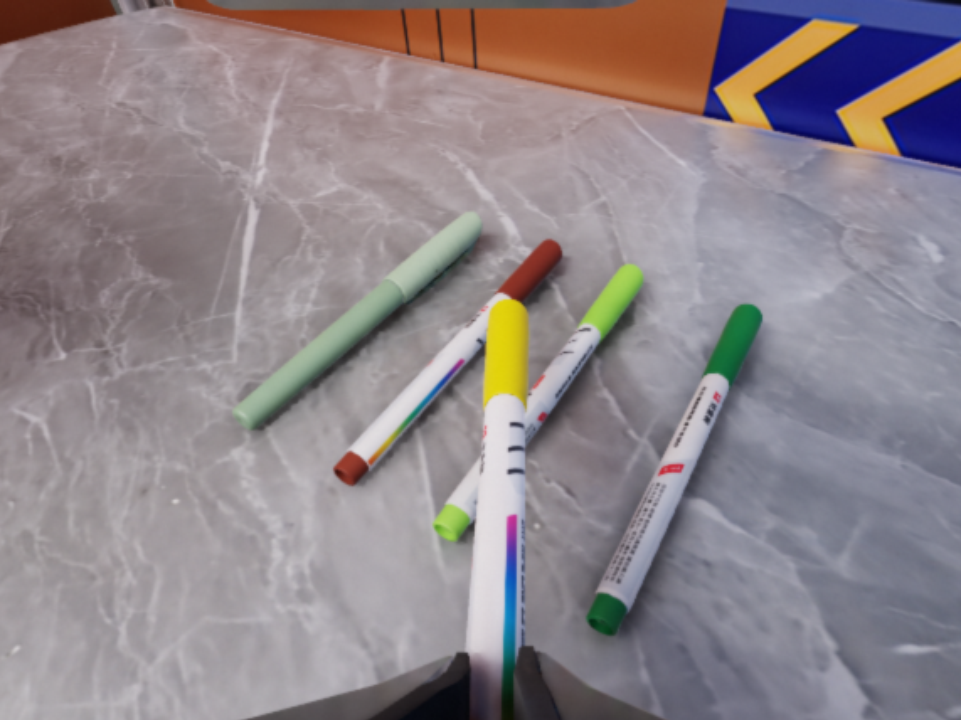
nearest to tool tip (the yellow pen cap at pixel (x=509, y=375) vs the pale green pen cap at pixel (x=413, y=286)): yellow pen cap
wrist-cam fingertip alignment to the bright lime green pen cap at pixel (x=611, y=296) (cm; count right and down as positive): (+4, -8)
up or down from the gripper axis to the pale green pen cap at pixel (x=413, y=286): up
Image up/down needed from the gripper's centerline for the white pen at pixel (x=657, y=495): up
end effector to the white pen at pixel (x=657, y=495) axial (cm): 8
